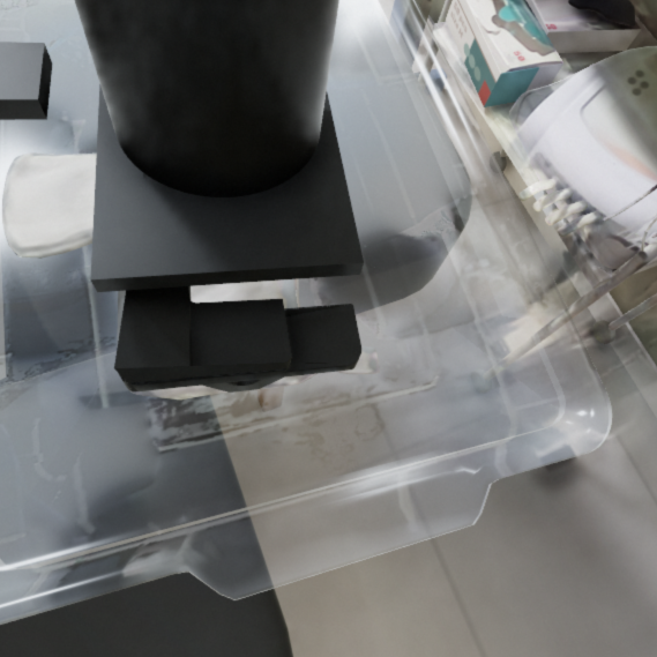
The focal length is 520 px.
Which is the more distant of the point at [147, 40] and the point at [288, 174]? -> The point at [288, 174] is more distant.
Estimate how far from the lens the point at [468, 59] is. A rough figure will do. -> About 81 centimeters from the camera.
Distance of the point at [217, 107] from the lens? A rough figure will do. -> It's about 11 centimeters away.
